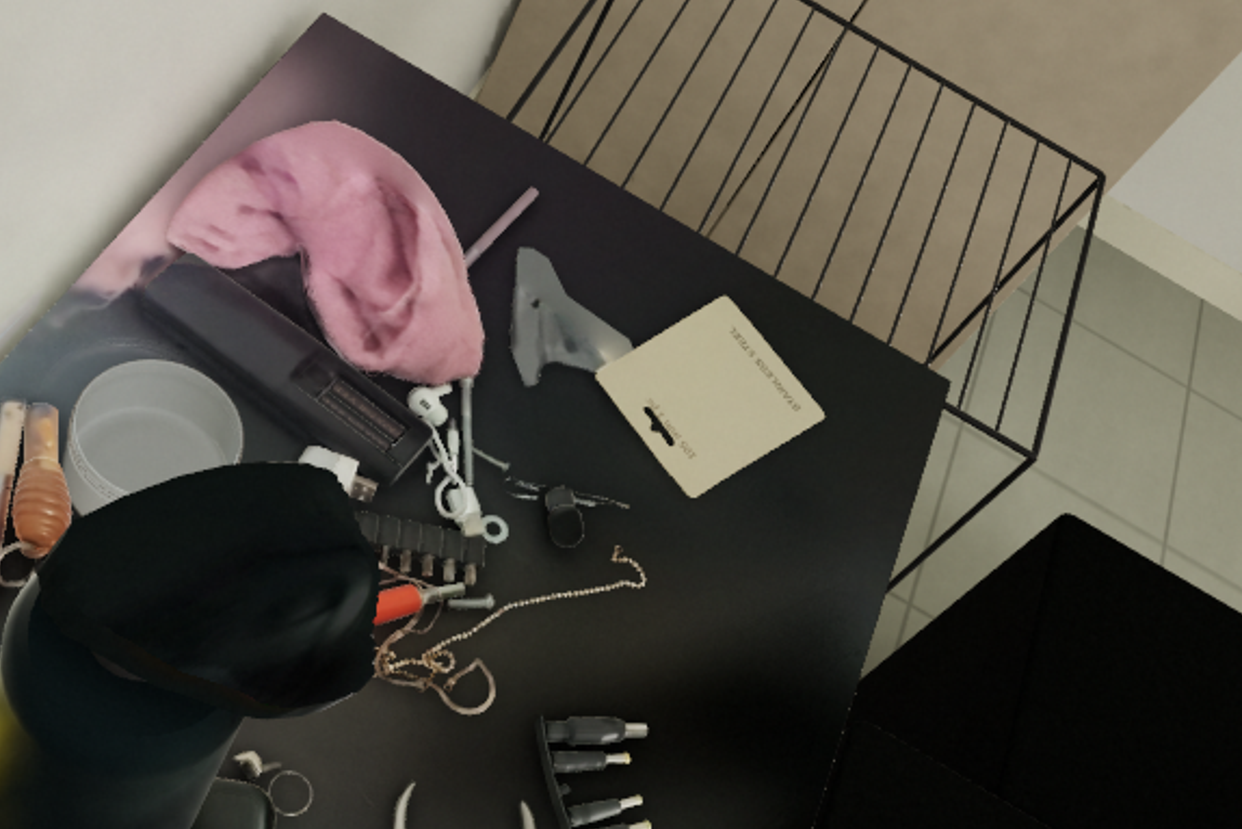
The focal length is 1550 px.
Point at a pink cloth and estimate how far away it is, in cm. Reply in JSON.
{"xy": [410, 265], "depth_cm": 83.5}
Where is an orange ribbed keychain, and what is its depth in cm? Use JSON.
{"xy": [40, 516], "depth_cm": 70.3}
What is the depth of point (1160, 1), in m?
1.572
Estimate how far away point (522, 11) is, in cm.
188.8
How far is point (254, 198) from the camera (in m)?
0.854
